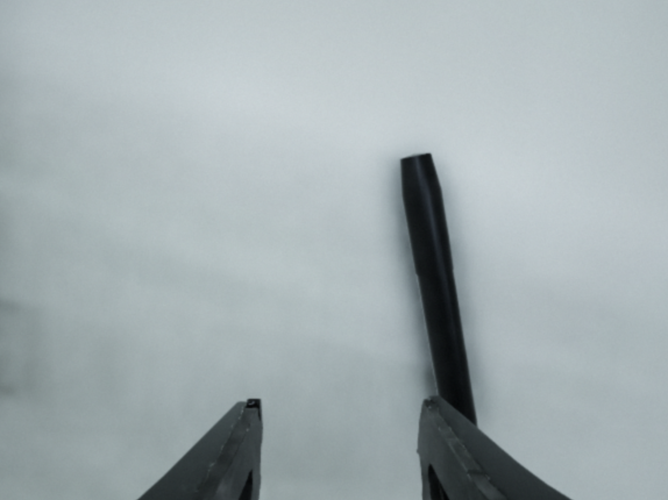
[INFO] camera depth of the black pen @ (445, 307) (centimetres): 14.4
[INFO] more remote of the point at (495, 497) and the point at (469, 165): point at (469, 165)
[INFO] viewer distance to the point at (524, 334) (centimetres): 16.1
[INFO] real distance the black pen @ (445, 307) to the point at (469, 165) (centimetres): 5.2
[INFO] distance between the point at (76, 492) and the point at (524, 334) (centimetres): 18.9
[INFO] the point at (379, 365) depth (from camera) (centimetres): 16.3
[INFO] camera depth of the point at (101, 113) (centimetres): 14.5
